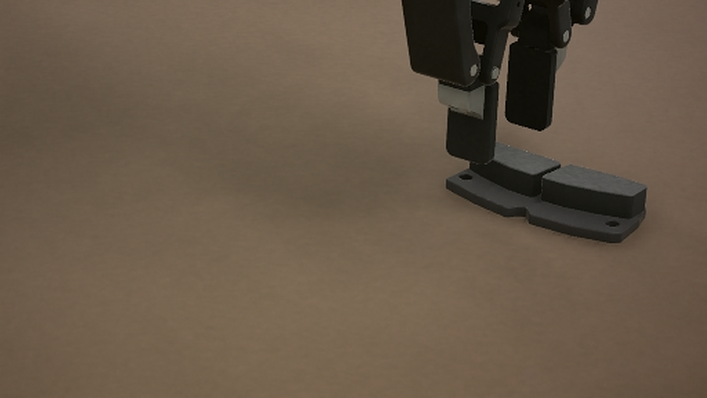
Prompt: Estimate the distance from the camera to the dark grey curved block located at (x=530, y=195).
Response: 88.0 cm

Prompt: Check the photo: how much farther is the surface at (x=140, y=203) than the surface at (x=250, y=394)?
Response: 14.8 cm

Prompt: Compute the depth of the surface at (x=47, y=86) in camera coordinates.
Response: 100.0 cm

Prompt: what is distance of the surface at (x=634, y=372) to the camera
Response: 75.0 cm

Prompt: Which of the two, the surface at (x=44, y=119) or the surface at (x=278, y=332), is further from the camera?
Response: the surface at (x=44, y=119)

